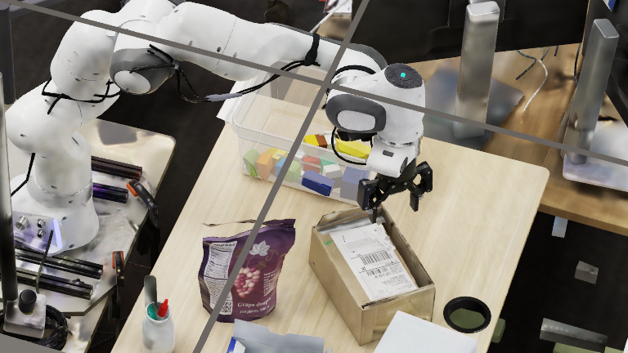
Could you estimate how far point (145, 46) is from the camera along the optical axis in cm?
417.6

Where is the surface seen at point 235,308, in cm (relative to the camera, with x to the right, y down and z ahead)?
(-15.1, 25.5, 451.3)

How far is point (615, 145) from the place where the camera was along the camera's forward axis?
16.565 ft

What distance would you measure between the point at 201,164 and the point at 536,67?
111.1 cm

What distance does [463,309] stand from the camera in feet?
18.593

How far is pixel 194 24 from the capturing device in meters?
4.147

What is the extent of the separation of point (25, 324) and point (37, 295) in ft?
0.237

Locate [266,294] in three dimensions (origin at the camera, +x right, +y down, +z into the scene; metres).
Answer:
(-0.092, 0.228, 4.507)

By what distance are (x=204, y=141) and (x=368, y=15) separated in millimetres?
1265

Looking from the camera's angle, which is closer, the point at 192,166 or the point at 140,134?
the point at 140,134

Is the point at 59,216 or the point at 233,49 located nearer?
the point at 233,49

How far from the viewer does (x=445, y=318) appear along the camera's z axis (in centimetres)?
456.5

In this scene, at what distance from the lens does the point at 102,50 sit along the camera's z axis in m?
4.247

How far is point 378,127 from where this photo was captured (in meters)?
4.213

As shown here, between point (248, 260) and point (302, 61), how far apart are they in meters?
0.414

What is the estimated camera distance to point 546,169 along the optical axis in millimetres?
4865

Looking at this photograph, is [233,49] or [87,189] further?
[87,189]
